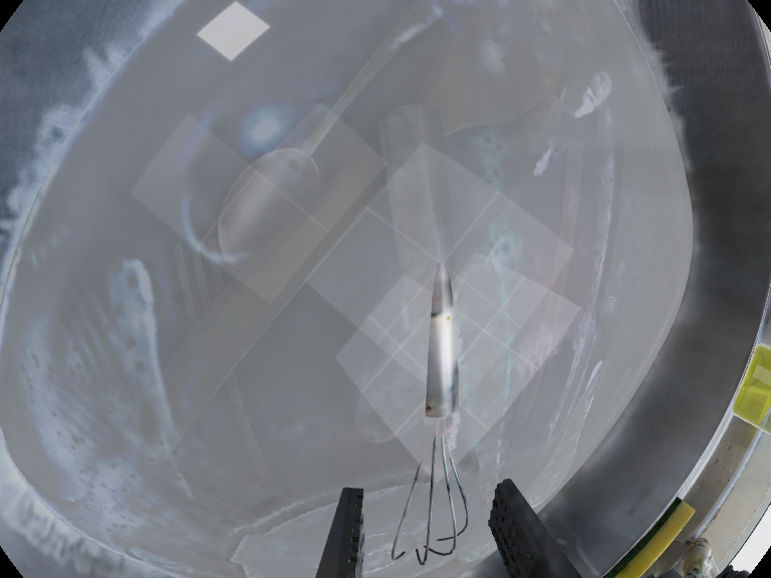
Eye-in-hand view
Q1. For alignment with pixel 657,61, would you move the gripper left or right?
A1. right

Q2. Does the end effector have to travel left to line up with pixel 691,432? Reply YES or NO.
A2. NO

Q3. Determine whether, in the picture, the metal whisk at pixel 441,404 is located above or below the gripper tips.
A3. above

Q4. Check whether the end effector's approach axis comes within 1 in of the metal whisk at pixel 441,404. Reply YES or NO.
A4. NO

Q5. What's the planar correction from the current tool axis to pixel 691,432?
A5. right: 20.9 cm and down: 2.8 cm

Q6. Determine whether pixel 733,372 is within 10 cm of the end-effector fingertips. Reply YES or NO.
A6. NO

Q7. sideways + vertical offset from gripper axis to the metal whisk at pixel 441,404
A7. right: 0.4 cm and up: 3.9 cm

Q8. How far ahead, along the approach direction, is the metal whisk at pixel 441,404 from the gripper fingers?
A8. around 1.2 cm

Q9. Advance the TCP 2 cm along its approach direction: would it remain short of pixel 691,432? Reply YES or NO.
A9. YES

